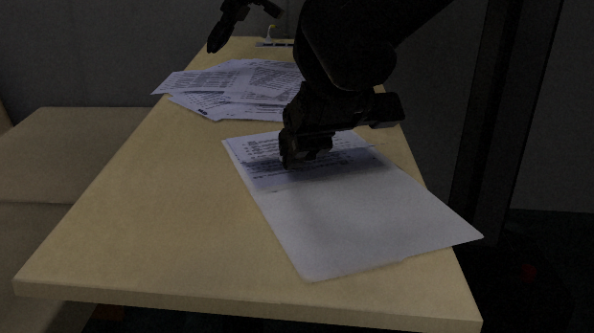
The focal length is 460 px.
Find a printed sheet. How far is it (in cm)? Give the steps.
Location: (192, 77)
Edge pixels: (162, 82), (249, 79)
Apparent size = √((249 − 162)² + (82 − 79)²) = 87 px
Physical size ≈ 26.5 cm
Distance = focal length × physical size / apparent size = 460 × 26.5 / 87 = 140.1 cm
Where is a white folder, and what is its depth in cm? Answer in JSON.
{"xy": [332, 225], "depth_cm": 71.8}
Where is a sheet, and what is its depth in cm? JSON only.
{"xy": [255, 151], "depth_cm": 94.1}
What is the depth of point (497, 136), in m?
1.06
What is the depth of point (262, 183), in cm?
83.4
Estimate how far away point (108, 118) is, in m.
1.96
